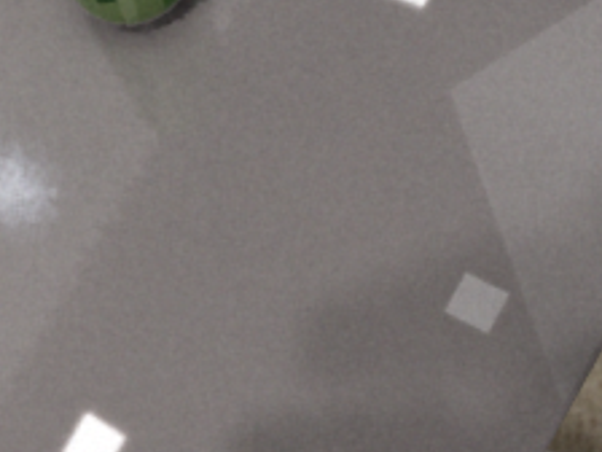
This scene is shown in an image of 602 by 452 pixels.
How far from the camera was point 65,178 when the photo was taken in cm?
22.6

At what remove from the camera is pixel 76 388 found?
0.651 feet

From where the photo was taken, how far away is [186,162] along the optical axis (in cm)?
23.1

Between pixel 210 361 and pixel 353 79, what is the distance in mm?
141

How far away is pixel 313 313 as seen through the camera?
0.214m

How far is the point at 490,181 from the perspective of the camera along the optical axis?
9.23 inches

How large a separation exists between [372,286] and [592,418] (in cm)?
102.5

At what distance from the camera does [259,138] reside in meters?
0.236

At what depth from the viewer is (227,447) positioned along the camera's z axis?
196 millimetres

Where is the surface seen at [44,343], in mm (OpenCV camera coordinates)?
(-120, 54, 203)

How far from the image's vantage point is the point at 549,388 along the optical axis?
211 mm

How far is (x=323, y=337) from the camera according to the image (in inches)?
8.33

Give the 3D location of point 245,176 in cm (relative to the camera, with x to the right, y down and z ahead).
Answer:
(-3.0, -2.0, 23.0)

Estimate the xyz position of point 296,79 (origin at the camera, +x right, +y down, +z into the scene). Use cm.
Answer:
(-0.8, -6.3, 24.5)
